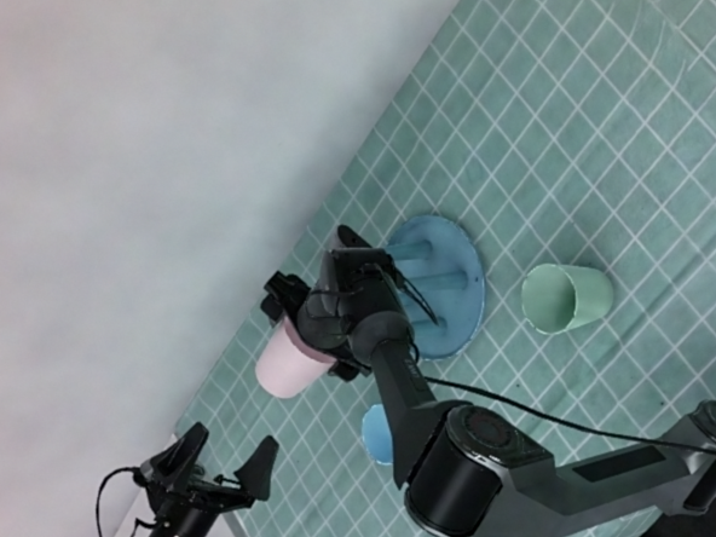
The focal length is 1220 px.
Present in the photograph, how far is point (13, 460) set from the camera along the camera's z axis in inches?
71.59

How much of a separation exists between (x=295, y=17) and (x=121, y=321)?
0.525 metres

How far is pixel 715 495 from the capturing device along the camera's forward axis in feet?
3.634

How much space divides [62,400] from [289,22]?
694 millimetres

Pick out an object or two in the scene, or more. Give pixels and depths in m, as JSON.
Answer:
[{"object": "green cup", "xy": [565, 295], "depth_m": 1.371}]

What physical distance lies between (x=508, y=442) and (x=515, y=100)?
23.88 inches

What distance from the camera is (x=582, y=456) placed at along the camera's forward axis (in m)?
1.387

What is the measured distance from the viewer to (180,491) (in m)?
1.330

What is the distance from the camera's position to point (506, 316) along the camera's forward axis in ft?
4.783

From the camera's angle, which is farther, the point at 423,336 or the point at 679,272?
the point at 423,336

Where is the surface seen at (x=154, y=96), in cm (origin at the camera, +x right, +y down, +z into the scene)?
(-22.1, -18.7, 135.2)

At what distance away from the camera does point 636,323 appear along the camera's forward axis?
1.321 metres

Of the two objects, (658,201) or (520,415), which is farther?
(520,415)

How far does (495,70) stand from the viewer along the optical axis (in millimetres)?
1451

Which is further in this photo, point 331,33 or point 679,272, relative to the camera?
point 331,33

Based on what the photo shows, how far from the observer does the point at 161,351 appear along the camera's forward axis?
178.7cm

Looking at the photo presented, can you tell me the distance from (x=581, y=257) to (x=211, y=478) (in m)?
0.841

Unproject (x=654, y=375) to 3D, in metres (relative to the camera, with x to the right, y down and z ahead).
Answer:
(0.321, 0.116, 1.309)
